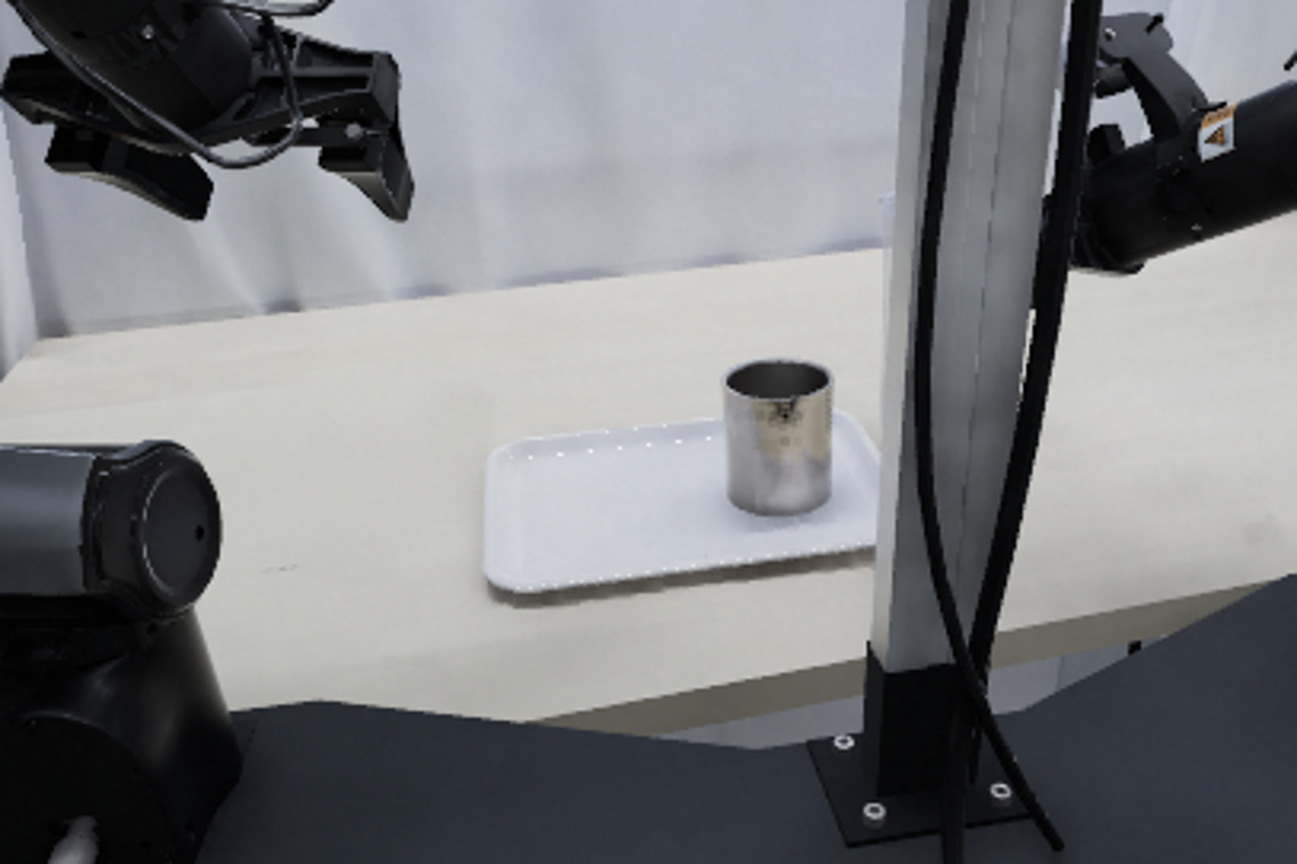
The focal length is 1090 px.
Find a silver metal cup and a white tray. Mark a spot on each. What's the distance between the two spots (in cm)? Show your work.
Silver metal cup: at (798, 444), depth ≈ 65.7 cm
White tray: at (645, 492), depth ≈ 71.5 cm
Difference in the image plane ≈ 10.1 cm
Depth difference = 71.5 − 65.7 = 5.8 cm
Distance = √(difference in the image plane² + depth difference²) = √(10.1² + 5.8²) = 11.6 cm
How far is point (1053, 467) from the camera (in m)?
0.733
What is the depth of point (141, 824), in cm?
37.5
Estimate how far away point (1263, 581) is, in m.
0.606
